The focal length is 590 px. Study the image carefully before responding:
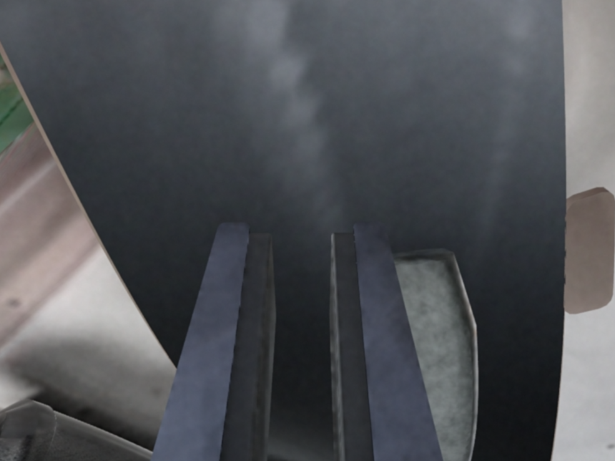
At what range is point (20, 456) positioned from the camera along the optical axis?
17.6cm

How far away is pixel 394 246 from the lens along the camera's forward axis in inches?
5.81

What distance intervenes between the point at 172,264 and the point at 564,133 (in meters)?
0.100

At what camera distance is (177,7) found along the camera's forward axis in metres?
0.096

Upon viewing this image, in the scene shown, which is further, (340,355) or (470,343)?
(470,343)

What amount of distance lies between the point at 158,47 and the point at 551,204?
0.107 m

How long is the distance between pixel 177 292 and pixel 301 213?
0.034 metres

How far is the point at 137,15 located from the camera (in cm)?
9.3

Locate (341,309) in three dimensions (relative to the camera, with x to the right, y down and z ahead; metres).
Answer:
(0.004, 0.009, 0.070)

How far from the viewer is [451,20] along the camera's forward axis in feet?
0.400

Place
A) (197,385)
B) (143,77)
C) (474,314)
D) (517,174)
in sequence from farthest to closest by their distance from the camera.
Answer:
(474,314) → (517,174) → (143,77) → (197,385)

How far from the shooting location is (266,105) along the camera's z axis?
0.114 m

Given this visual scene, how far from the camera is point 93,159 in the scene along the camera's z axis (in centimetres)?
10.5

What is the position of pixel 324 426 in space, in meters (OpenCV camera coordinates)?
(0.006, 0.067, 0.202)

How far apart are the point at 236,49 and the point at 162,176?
0.093ft

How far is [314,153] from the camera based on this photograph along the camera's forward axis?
0.409 ft

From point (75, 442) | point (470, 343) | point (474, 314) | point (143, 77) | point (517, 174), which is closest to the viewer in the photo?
point (143, 77)

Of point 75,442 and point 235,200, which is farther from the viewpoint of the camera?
point 75,442

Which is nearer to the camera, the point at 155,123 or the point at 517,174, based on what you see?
the point at 155,123

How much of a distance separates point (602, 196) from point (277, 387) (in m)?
0.107

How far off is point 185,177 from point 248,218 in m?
0.019

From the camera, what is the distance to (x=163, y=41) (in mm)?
98

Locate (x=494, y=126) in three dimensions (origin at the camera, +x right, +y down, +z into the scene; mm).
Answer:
(44, -25, 138)
